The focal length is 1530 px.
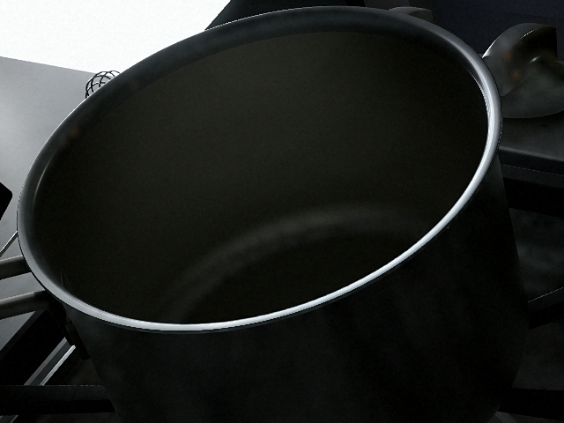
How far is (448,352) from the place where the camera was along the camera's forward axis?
49.5 cm

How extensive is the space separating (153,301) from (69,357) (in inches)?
3.27

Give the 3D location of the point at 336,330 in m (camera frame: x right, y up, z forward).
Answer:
(0.017, -0.037, 0.467)

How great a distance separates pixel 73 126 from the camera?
56.0cm

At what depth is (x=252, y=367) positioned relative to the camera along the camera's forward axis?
472 mm

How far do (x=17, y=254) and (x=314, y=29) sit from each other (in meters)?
0.25

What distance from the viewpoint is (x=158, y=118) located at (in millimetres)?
588

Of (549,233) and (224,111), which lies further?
(549,233)

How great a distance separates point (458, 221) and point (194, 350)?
0.300 feet

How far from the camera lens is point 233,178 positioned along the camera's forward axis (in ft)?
2.02

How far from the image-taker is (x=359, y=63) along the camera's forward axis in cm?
57.9

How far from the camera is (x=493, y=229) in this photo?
1.645 ft

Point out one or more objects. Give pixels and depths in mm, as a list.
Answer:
- pot [173,240]: 614 mm

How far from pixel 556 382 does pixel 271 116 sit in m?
0.17

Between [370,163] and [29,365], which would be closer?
[370,163]

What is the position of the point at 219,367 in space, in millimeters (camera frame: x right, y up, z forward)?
(-19, -48, 474)

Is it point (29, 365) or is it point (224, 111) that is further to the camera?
point (29, 365)

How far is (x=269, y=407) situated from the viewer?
0.48 m
